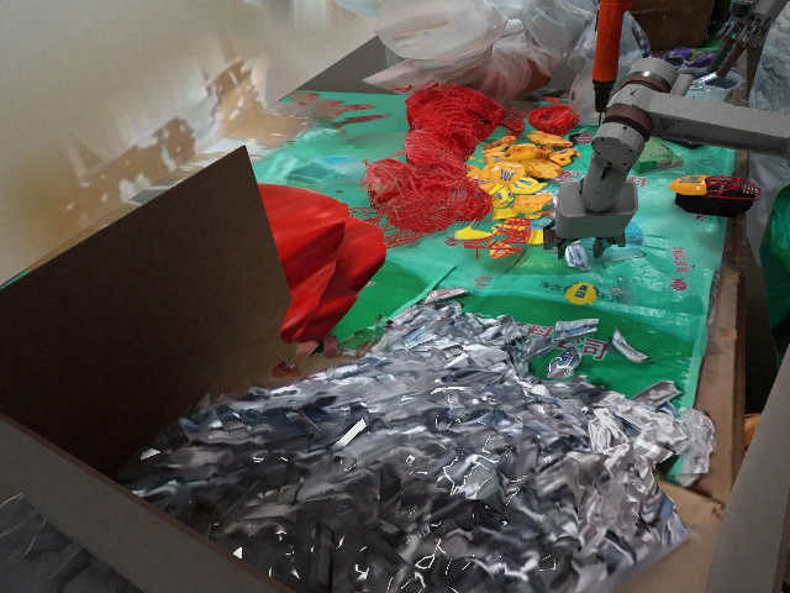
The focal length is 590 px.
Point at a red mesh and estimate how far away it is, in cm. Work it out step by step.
Location: (438, 197)
Edge pixels: (382, 208), (449, 195)
Apparent span = sqrt((449 - 382)^2 + (208 - 195)^2) = 68 px
Physical span: about 11.3 cm
Distance from the camera = focal length * physical span / apparent span = 590 * 11.3 / 68 = 98.0 cm
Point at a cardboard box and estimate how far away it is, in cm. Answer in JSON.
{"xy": [67, 358], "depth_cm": 49.6}
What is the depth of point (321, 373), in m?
0.693
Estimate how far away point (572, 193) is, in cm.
68.5
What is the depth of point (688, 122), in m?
0.527
